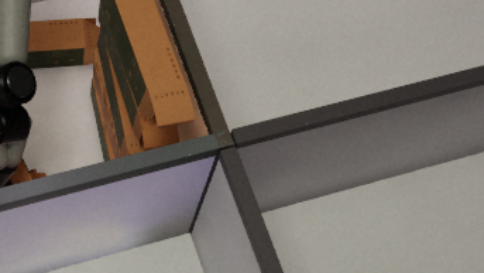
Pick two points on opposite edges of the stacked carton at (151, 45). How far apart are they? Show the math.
True size ~ 8.1 cm
Edges: (120, 57), (169, 40)
Size in the image = sqrt((169 - 120)**2 + (57 - 40)**2) = 52 px
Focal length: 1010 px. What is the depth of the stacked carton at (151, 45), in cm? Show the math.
Distance from the camera = focal length * true size / size in the image = 1010 * 8.1 / 52 = 157.3 cm
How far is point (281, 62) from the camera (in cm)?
194.5
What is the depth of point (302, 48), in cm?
196.2
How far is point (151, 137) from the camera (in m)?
1.51
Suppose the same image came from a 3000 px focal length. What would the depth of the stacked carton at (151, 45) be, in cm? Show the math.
Distance from the camera = focal length * true size / size in the image = 3000 * 8.1 / 52 = 467.3 cm
